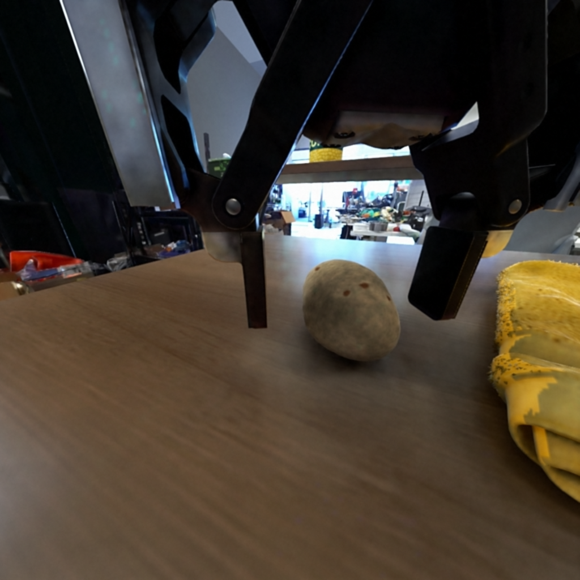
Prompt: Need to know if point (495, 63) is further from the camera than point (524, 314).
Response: Nope.

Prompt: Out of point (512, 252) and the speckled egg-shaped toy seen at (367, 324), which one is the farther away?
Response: Point (512, 252).

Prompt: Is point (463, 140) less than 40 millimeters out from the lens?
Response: Nope.

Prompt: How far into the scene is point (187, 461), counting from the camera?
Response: About 53 millimeters.

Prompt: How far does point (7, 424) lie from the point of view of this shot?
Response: About 62 millimeters.

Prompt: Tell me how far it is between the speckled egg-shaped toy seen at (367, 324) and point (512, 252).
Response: About 386 millimeters.

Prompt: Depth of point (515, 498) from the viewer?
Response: About 47 millimeters.

